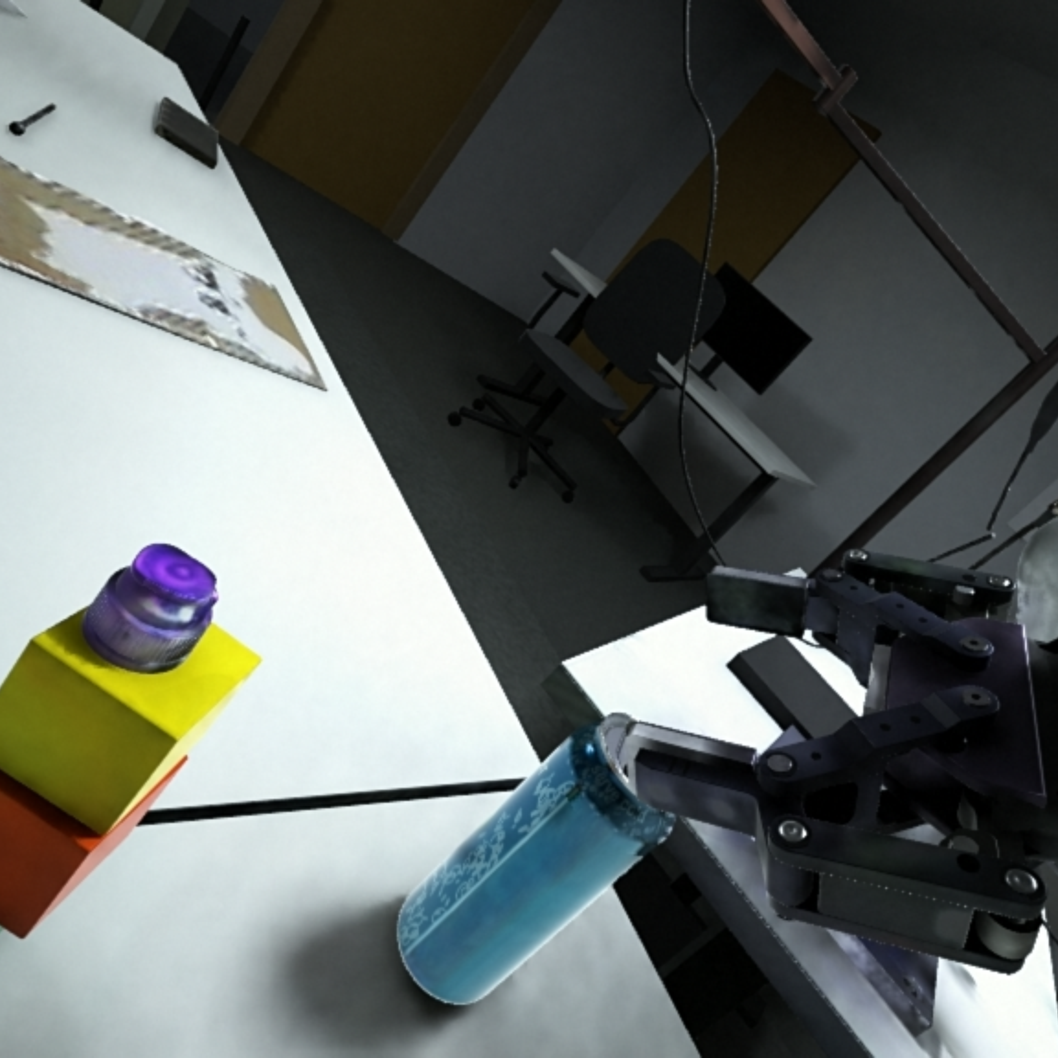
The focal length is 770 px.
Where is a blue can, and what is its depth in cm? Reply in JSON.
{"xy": [596, 829], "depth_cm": 33.8}
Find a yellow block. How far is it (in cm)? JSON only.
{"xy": [46, 700], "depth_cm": 22.3}
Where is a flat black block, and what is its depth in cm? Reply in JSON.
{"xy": [171, 129], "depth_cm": 105.7}
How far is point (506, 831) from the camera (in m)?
0.36
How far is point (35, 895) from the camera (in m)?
0.24
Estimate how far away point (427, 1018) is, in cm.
37.8
